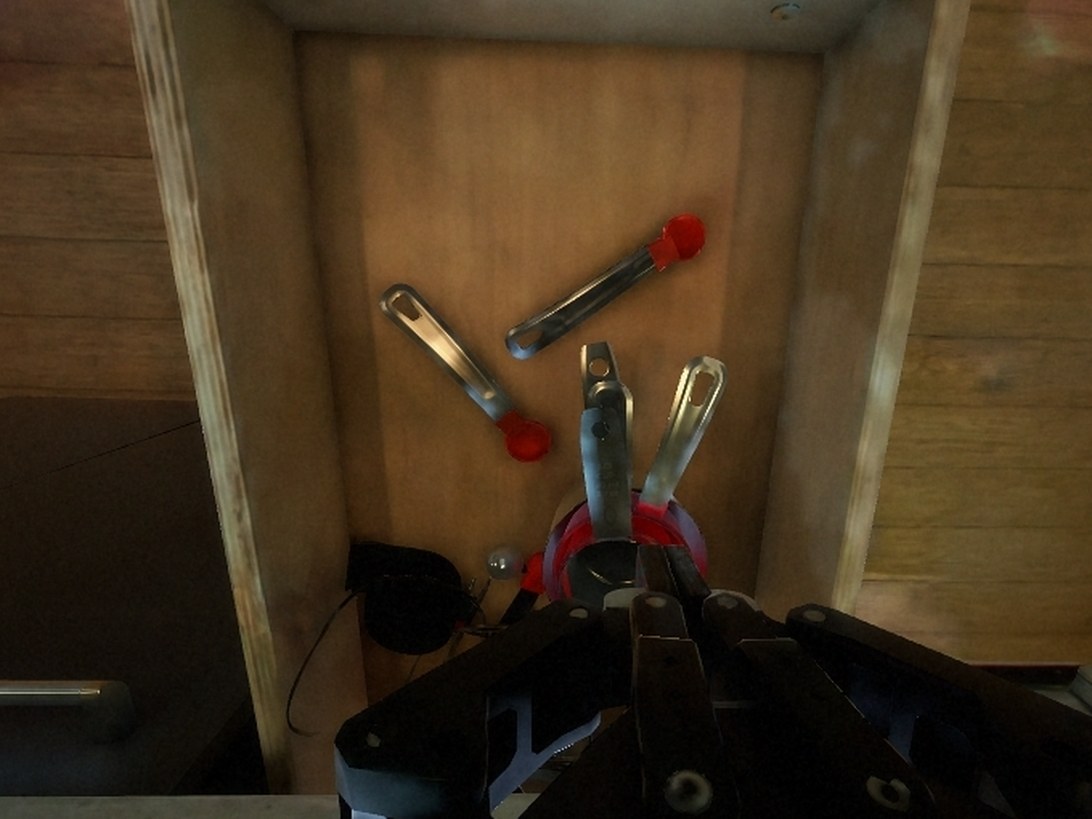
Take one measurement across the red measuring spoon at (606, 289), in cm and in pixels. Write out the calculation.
Real size ≈ 11.4 cm
Edge pixels: (512, 354), (703, 224)
Apparent size = sqrt((703 - 512)^2 + (354 - 224)^2) = 231 px
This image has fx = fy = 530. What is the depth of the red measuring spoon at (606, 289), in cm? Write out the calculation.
Depth = focal length * real size / apparent size = 530 * 11.4 / 231 = 26.2 cm
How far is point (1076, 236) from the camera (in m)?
1.006
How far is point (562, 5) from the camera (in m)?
0.210
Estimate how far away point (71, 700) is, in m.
0.239
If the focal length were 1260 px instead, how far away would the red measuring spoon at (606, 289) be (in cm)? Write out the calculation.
Depth = focal length * real size / apparent size = 1260 * 11.4 / 231 = 62.2 cm
